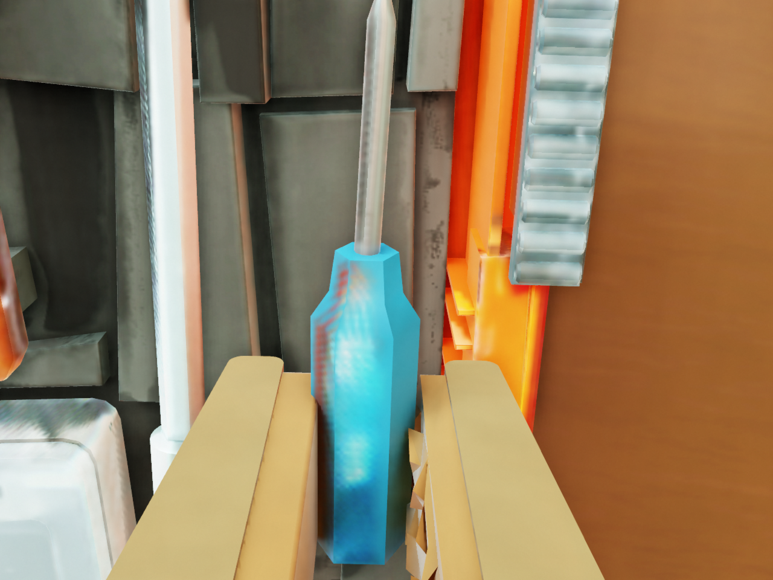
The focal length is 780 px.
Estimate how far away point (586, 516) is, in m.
0.113
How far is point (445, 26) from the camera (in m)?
0.076
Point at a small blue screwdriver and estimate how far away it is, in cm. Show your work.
Pixel: (375, 428)
Endpoints: (365, 55), (365, 564)
Span in pixels = 564 - 55 = 509 px
Real span ≈ 3.7 cm
Depth = focal length × real span / span in pixels = 780 × 3.7 / 509 = 5.7 cm
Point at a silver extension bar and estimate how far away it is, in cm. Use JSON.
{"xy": [185, 363], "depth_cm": 7.6}
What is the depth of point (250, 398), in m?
0.056
